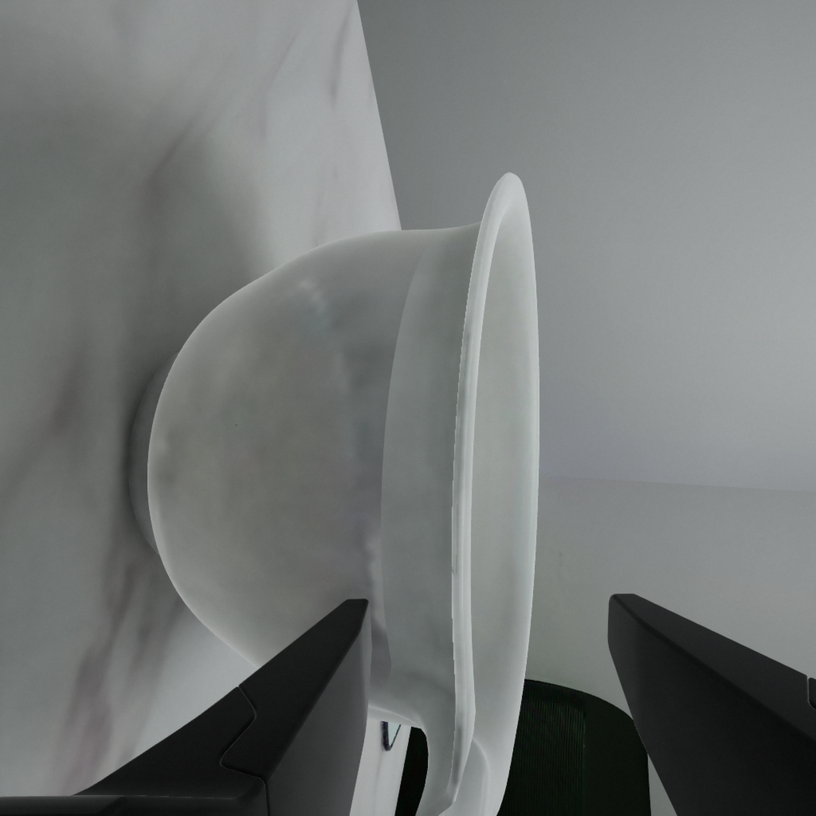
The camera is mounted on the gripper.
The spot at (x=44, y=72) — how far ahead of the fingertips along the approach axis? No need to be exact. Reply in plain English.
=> 3 in or so.
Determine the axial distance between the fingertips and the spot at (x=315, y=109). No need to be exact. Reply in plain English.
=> Something like 11 in.
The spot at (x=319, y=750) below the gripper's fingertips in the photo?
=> Yes.
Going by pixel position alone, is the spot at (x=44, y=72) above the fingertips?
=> Yes.
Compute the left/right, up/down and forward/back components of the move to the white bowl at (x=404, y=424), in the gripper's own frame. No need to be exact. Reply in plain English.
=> It's 1 in to the left, 1 in up and 2 in forward.
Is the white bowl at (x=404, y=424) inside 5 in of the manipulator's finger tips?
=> Yes
